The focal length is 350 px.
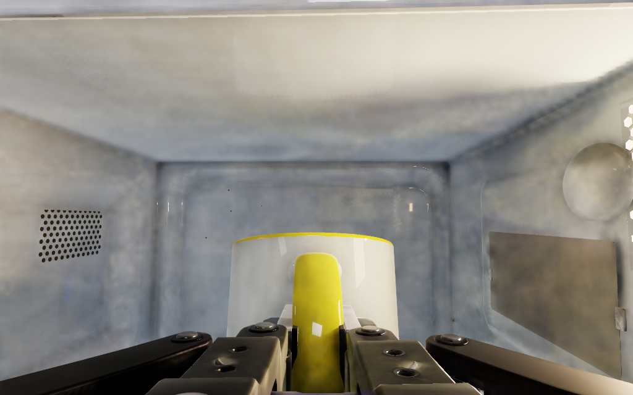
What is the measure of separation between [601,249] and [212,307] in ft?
1.004

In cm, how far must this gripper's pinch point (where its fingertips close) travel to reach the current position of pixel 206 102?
11.3

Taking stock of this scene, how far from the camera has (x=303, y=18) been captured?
0.315ft

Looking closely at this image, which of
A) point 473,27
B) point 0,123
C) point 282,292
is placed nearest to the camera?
point 473,27

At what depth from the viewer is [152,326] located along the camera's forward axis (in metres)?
0.328

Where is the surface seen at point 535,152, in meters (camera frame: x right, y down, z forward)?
(0.117, -0.024, 0.190)

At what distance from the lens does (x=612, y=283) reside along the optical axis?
0.440ft

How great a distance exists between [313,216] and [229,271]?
0.321ft

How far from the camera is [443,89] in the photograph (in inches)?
5.79

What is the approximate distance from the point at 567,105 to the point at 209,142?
21.0 centimetres

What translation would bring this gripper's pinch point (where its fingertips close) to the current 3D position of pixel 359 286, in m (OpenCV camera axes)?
(0.017, -0.015, 0.010)

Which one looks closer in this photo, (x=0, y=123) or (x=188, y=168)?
(x=0, y=123)

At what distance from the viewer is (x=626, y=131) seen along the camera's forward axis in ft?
0.429

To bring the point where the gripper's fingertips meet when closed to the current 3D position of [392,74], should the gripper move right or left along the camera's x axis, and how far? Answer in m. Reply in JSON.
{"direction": "right", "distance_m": 0.028}

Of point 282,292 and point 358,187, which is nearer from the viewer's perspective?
point 282,292

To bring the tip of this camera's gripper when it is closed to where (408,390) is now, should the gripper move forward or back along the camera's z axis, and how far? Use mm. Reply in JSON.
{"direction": "back", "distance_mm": 92}

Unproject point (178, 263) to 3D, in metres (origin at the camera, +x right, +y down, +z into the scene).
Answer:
(-0.133, 0.064, 0.344)

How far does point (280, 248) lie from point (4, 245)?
0.560 ft

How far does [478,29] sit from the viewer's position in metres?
0.101

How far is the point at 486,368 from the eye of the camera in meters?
0.070

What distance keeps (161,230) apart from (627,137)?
1.104 feet

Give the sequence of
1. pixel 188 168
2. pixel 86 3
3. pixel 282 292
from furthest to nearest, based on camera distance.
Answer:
pixel 188 168 > pixel 282 292 > pixel 86 3

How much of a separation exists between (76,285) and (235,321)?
0.176 metres

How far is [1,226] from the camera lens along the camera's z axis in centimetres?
19.8

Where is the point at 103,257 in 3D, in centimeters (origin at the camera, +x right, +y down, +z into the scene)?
(-17.2, 4.9, 28.6)

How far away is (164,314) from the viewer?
1.090ft

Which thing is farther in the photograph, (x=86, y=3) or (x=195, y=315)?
(x=195, y=315)
